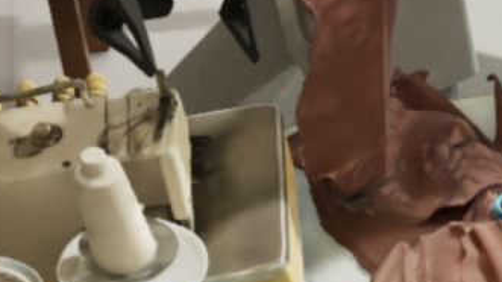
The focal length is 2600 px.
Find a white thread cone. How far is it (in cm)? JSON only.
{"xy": [114, 252], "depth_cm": 199.2}
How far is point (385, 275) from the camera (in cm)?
219.7
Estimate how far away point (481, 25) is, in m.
3.019
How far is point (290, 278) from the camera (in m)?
2.184
